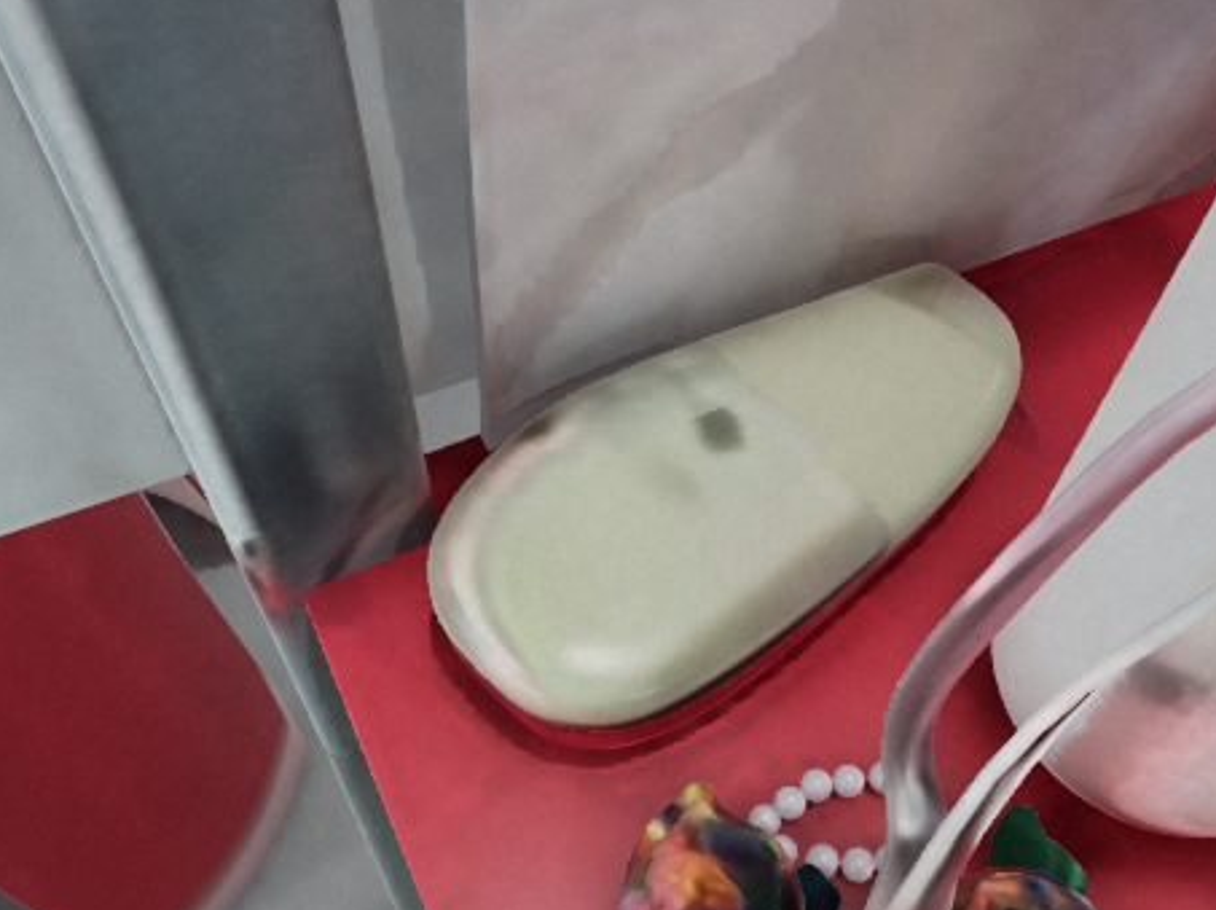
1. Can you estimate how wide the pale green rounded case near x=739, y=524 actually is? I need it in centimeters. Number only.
7.4
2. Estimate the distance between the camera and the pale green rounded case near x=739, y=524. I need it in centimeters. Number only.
27.7
